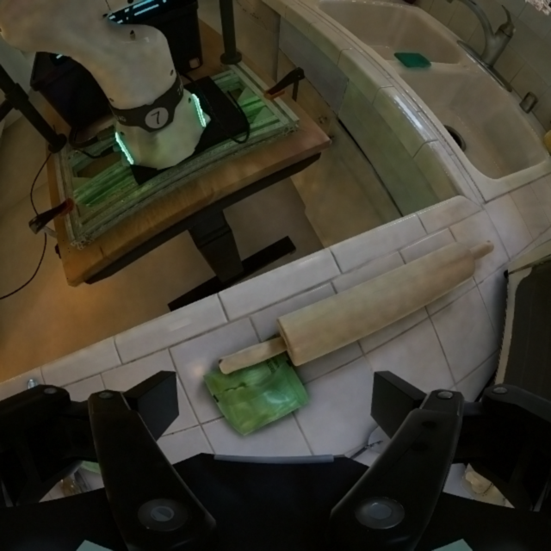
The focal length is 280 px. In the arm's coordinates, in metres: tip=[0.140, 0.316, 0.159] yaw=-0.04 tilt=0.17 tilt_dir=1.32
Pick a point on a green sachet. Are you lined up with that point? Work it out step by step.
Green sachet: pixel (248, 402)
Going straight down, the gripper lands at: (269, 360)
Error right in the image ≈ -0.025 m
Error up in the image ≈ -0.049 m
Image right, in the arm's axes = (cos(yaw), sin(yaw)) = (cos(-0.04), sin(-0.04)) = (0.999, -0.040)
Image up, in the arm's axes = (-sin(yaw), cos(yaw)) = (0.040, 0.999)
Move = error right · image right + error up · image up = -0.025 · (0.999, -0.040) + (-0.049) · (0.040, 0.999) = (-0.027, -0.048) m
Target = tip + move = (0.140, 0.316) + (-0.027, -0.048) = (0.113, 0.268) m
Distance to move = √((-0.027)² + (-0.048)²) = 0.055 m
Lined up (within 0.02 m)? 0.055 ≥ 0.02, so no
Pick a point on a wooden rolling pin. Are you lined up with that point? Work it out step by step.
Wooden rolling pin: pixel (332, 316)
Going straight down, the gripper lands at: (269, 360)
Error right in the image ≈ 0.064 m
Error up in the image ≈ 0.047 m
Image right, in the arm's axes = (cos(yaw), sin(yaw)) = (cos(-0.04), sin(-0.04)) = (0.999, -0.040)
Image up, in the arm's axes = (-sin(yaw), cos(yaw)) = (0.040, 0.999)
Move = error right · image right + error up · image up = 0.064 · (0.999, -0.040) + 0.047 · (0.040, 0.999) = (0.066, 0.044) m
Target = tip + move = (0.140, 0.316) + (0.066, 0.044) = (0.206, 0.360) m
Distance to move = √(0.066² + 0.044²) = 0.079 m
Lined up (within 0.02 m)? 0.079 ≥ 0.02, so no
